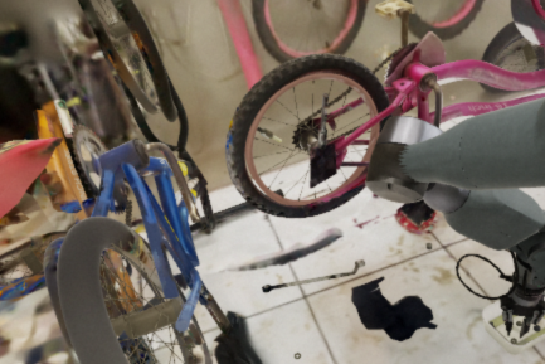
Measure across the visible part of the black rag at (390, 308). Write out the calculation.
Actual span ≈ 17.1 cm
Edges: (361, 322), (419, 296)
Span in the image = √((419 − 361)² + (322 − 296)²) = 64 px
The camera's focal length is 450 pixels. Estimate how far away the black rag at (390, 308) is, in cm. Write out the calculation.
Distance = focal length × actual span ÷ span in the image = 450 × 17.1 ÷ 64 = 120.2 cm
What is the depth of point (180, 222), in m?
1.02
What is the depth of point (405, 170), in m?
0.59
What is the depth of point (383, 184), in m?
0.63
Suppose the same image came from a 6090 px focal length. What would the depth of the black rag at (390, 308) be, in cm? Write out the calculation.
Distance = focal length × actual span ÷ span in the image = 6090 × 17.1 ÷ 64 = 1627.2 cm
